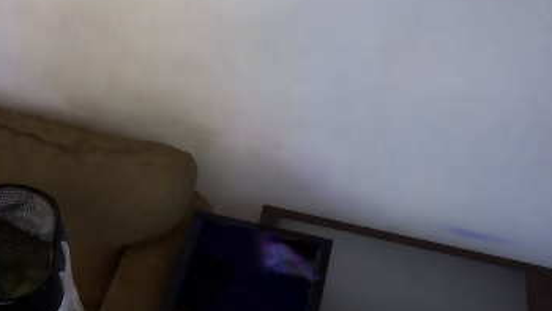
### how far away is the spot at (283,59) from the camera in this shot
(Unit: meters)
2.16

### Is the spot at (196,152) out past 5m from the camera?
no

### how much further is the spot at (453,250) than the spot at (106,24) from the cam
(Unit: meters)
0.34

### Need depth of the spot at (254,157) from the camera. (Unit: meters)
2.42

### What is the depth value of the spot at (439,70)? (Unit: meters)
2.12

### Distance from the spot at (283,59) to the spot at (453,250)? (Unit: meters)
0.80

### Give me the range from the camera to the spot at (147,204). (Unit: meters)
2.17

